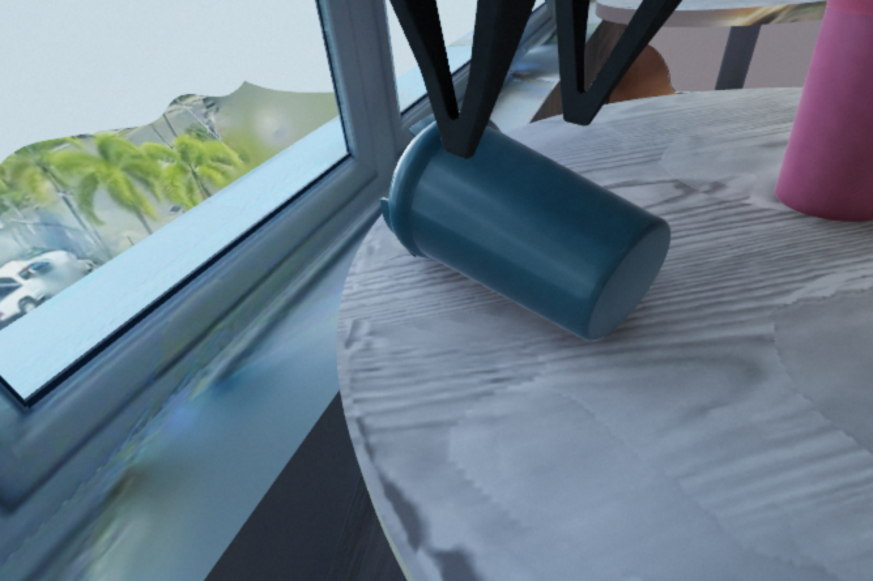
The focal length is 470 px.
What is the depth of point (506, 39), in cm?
15.2
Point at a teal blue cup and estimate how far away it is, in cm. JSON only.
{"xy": [539, 221], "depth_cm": 20.6}
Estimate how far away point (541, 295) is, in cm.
21.1
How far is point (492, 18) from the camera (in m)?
0.146
